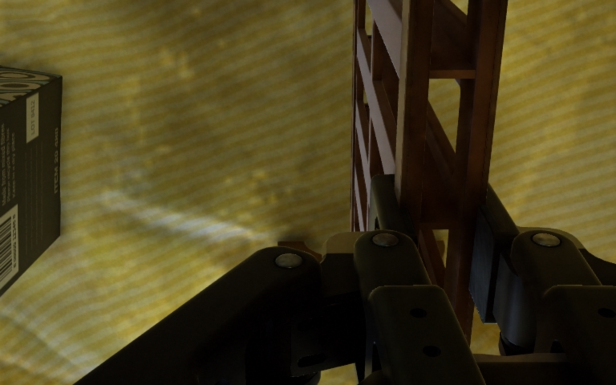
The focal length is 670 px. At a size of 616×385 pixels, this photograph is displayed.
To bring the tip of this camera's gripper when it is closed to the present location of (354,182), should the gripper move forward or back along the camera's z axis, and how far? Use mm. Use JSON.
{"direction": "forward", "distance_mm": 177}

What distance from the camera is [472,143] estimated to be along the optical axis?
0.465 ft

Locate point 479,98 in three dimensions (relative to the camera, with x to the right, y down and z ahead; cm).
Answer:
(3.5, -1.9, 13.8)

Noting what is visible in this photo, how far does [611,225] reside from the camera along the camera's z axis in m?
0.418

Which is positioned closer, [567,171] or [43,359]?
[567,171]

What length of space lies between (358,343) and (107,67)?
0.317 m

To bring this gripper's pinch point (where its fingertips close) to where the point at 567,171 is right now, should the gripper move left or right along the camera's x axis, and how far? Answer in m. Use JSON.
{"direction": "right", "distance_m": 0.132}

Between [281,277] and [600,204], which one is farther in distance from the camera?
[600,204]

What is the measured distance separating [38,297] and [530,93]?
0.345m

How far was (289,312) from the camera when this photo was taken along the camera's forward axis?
11.9 centimetres

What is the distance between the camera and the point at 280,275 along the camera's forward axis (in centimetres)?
11.7

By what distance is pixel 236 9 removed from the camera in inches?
15.32

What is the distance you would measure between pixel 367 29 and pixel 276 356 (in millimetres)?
300

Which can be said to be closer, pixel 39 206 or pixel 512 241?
pixel 512 241

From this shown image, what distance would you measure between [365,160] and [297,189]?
6.31 inches

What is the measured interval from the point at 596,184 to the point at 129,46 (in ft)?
0.967

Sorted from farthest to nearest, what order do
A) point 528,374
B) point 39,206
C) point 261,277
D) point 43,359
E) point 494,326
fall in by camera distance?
point 43,359, point 494,326, point 39,206, point 261,277, point 528,374

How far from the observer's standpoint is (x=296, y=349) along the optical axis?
12.2cm

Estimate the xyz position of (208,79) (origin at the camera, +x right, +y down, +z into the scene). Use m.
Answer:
(-0.060, -0.068, 0.406)

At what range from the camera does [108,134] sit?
410 millimetres

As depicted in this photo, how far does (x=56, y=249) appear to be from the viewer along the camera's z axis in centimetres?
44.2

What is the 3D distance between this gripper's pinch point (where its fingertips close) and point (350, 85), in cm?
24.4

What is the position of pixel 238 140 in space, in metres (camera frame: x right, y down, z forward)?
(-0.043, -0.032, 0.418)

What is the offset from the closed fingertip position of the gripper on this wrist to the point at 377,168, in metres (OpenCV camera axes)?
(-0.004, -0.013, 0.077)

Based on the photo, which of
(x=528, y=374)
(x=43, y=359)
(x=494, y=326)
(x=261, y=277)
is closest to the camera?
(x=528, y=374)

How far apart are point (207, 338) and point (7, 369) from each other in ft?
1.423

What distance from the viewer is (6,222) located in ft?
1.176
